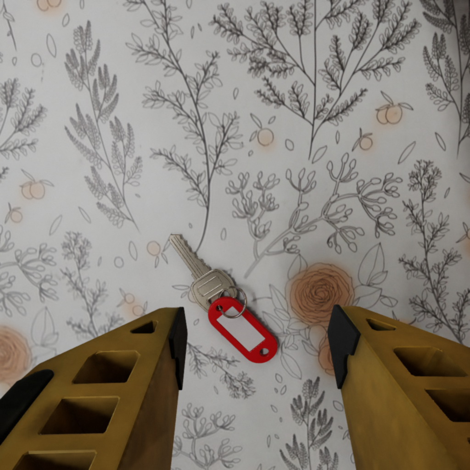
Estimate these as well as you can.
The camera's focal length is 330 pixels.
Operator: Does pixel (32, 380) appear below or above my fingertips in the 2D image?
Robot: Below.
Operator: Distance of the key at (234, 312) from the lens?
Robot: 195 mm.
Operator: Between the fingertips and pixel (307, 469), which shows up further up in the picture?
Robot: The fingertips.
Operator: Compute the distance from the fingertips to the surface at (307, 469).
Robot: 183 mm.
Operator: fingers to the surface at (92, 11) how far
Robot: 178 mm.
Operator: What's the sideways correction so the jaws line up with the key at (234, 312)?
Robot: Left 8 mm.
